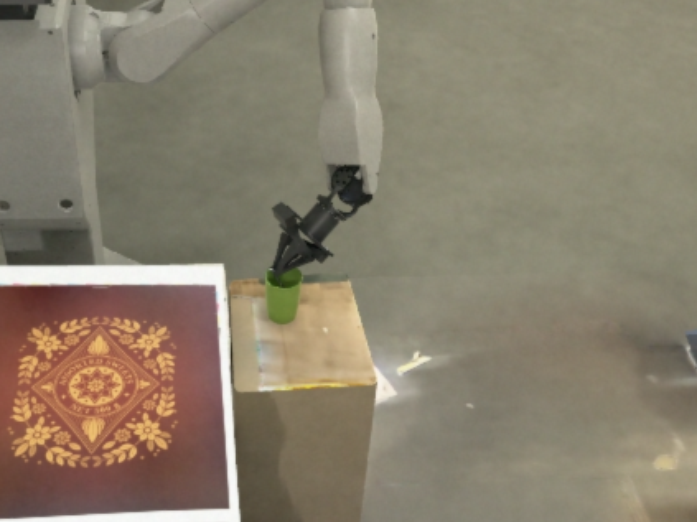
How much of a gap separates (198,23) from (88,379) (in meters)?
0.686

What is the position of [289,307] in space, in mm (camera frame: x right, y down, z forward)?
(-112, 87, 1851)

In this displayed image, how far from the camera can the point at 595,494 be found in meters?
2.623

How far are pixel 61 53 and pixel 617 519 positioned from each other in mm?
1810

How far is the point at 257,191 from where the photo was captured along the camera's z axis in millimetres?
3496

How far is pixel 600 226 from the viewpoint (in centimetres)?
349.5

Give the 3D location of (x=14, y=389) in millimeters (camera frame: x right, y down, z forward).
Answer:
(-491, 189, 1414)

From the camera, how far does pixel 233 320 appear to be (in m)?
1.884

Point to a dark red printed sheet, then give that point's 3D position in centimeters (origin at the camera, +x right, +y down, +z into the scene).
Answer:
(127, 440), at (-31.1, 25.4, 136.7)

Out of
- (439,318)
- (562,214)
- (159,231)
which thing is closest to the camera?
(439,318)

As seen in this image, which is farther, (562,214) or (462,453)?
(562,214)

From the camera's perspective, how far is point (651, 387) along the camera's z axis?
293.1 cm

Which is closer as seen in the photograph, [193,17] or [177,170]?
[193,17]

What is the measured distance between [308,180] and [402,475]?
131.9 centimetres

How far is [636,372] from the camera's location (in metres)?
2.972

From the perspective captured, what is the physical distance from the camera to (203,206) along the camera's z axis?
11.184 feet

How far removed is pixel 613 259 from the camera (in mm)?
3364

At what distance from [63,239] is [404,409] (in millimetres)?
1182
